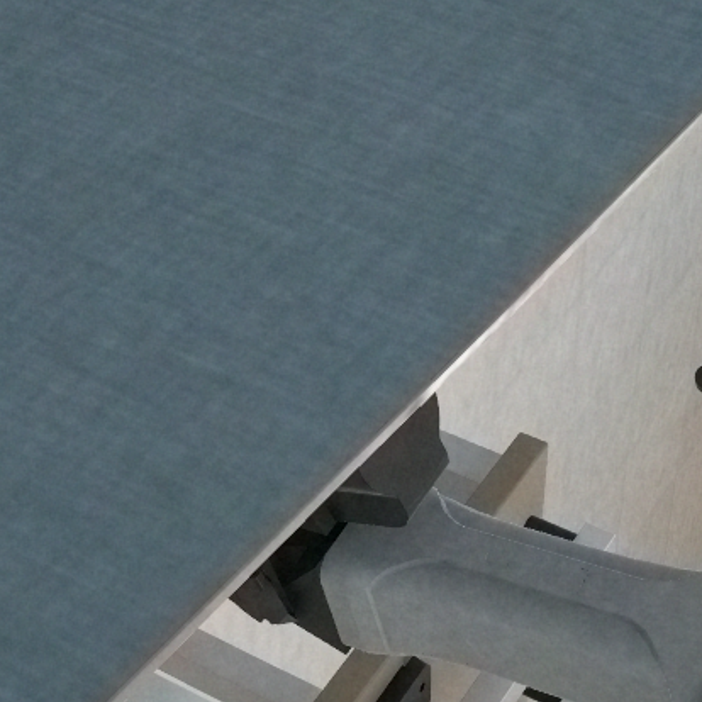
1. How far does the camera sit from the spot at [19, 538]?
Looks like 55.6 cm.
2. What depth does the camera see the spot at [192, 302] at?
That's 63.7 cm.
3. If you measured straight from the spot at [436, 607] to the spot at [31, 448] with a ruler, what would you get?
Somewhere around 32.1 cm.
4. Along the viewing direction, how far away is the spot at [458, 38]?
About 76.5 cm.
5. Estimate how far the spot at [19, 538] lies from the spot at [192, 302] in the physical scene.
They're about 11.2 cm apart.
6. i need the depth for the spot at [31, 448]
The spot at [31, 448] sits about 58.3 cm away.
